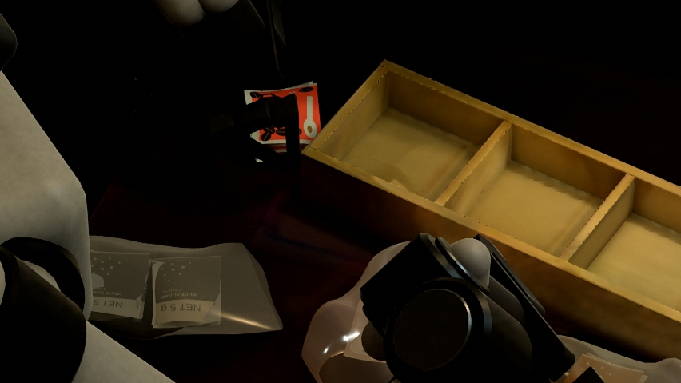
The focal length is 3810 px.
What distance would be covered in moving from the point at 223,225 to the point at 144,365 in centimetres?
70.4

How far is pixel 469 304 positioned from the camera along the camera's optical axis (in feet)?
6.576

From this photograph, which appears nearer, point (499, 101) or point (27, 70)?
point (499, 101)

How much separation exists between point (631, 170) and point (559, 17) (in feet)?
0.774

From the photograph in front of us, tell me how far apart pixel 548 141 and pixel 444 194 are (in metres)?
0.098

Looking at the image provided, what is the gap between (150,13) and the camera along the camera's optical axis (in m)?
3.330

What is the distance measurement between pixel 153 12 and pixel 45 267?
117.5cm

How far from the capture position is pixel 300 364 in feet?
9.124

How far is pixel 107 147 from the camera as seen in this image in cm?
347.6

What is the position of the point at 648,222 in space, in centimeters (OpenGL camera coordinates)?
(23.1, -2.3, -286.2)

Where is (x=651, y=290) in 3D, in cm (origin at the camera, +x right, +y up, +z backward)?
(22.9, -7.3, -281.3)

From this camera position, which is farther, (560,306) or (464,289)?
(560,306)

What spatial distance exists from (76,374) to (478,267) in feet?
0.767

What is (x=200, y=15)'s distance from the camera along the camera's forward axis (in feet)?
9.248

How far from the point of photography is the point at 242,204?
2.895m

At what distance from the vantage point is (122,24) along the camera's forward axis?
3.355 metres

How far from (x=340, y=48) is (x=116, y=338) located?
13.84 inches

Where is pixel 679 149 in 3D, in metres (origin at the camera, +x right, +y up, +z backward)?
(0.261, 0.032, -2.937)

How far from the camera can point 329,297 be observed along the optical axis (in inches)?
111.33

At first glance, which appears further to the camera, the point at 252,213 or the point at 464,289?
the point at 252,213

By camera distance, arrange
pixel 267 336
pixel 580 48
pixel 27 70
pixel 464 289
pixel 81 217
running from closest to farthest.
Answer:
pixel 464 289 < pixel 81 217 < pixel 267 336 < pixel 580 48 < pixel 27 70

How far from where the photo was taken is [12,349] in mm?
2082

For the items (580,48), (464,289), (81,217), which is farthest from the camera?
(580,48)
